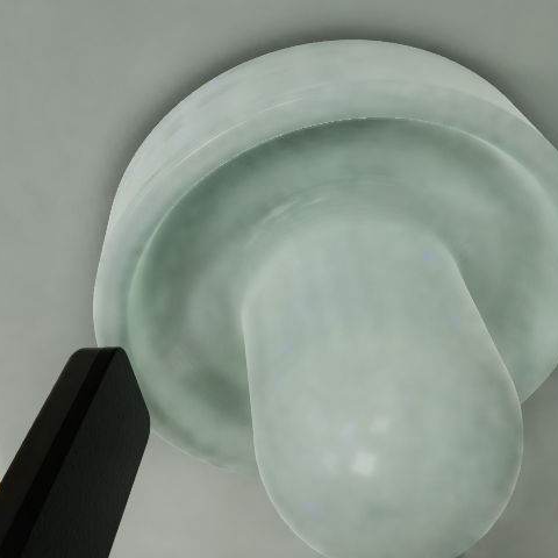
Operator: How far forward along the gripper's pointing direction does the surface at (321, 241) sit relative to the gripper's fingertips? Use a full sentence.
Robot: The gripper's remaining advance to be level with the surface at (321, 241) is 1.0 centimetres.
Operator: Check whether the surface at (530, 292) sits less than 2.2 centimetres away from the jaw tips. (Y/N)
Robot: N
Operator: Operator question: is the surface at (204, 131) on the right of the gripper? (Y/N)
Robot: N
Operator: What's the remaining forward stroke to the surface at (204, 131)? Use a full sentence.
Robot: The axial distance from the jaws to the surface at (204, 131) is 0.7 centimetres.
